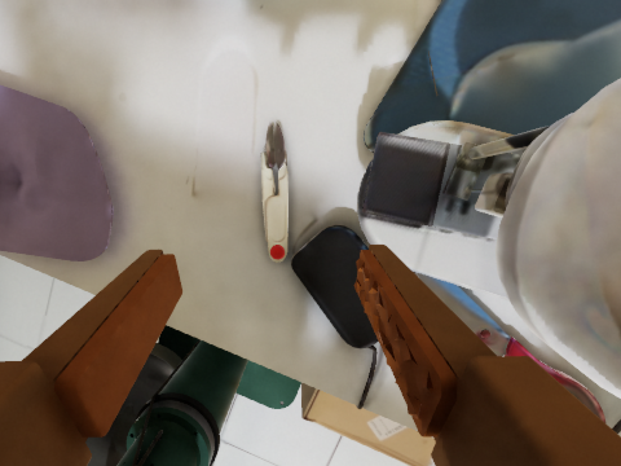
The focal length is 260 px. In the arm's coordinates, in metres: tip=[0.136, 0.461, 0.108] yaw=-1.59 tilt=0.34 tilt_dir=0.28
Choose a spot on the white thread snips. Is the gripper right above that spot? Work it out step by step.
White thread snips: at (273, 225)
Where the gripper would land: (295, 223)
Error right in the image ≈ -0.018 m
Error up in the image ≈ 0.000 m
Image right, in the arm's axes = (cos(yaw), sin(yaw)) = (cos(-1.59), sin(-1.59)) = (-0.019, -1.000)
Image up, in the arm's axes = (-sin(yaw), cos(yaw)) = (1.000, -0.019)
Move = error right × image right + error up × image up = -0.018 × (-0.019, -1.000) + 0.000 × (1.000, -0.019) = (0.000, 0.018) m
Goal = tip + move = (0.136, 0.461) + (0.000, 0.018) = (0.136, 0.479) m
Length of the move = √(0.000² + 0.018²) = 0.018 m
Lined up (within 0.02 m)? 0.018 < 0.02, so yes
